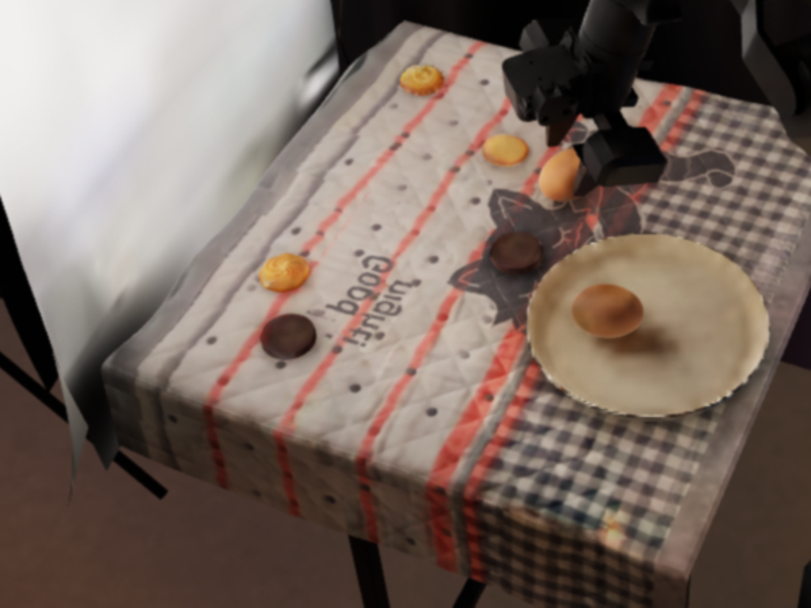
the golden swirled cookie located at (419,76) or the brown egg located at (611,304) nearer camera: the brown egg
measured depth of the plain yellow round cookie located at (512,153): 1.40 meters
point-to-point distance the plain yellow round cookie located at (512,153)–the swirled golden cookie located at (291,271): 0.24 meters
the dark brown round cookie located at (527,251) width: 0.05 meters
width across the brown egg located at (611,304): 0.06 meters
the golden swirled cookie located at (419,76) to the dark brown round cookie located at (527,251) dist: 0.26 meters
